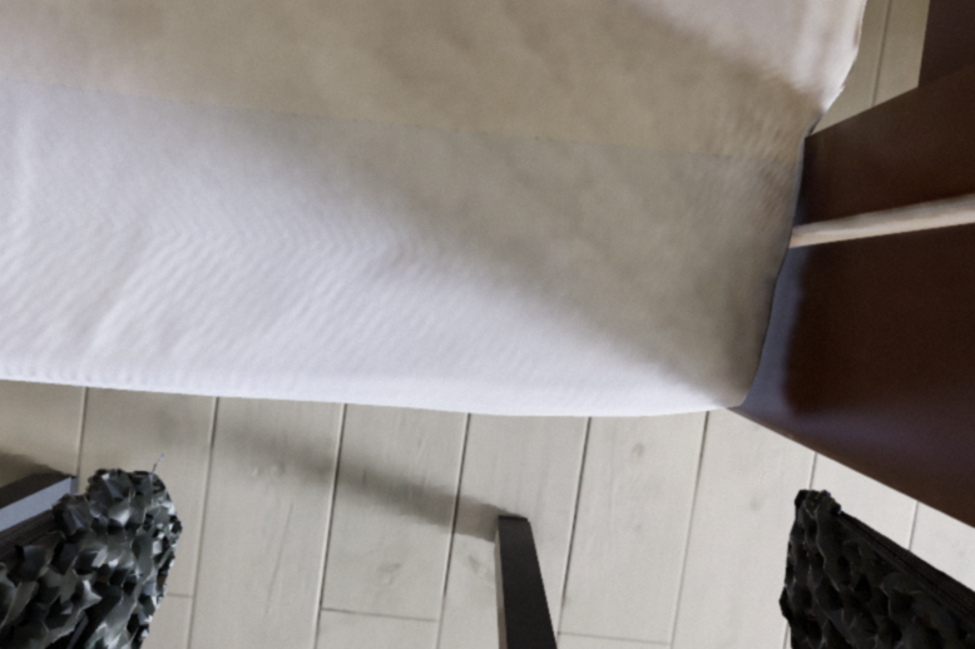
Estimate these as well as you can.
The TCP must translate sideways to align with point column 196, row 367, by 168 millimetres to the left.
Point column 881, row 366 appears at a camera distance of 285 millimetres.
Relative to the gripper, point column 881, row 366 is on the right.
